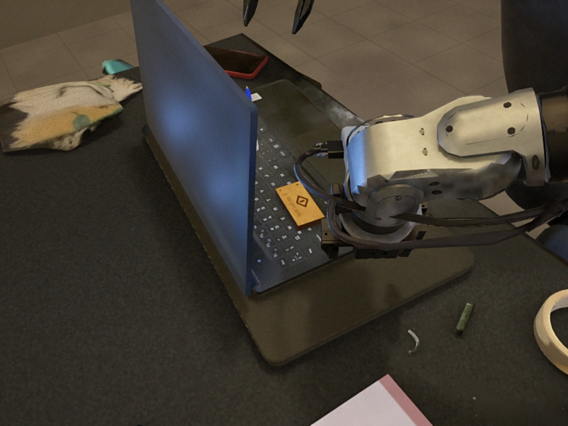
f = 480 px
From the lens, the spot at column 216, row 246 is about 53.9cm away.
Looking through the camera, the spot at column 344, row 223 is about 38.5cm away.
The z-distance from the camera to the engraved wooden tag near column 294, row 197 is 57.8cm.
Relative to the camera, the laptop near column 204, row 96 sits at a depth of 42.8cm.
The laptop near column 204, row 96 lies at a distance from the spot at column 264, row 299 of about 21.8cm.
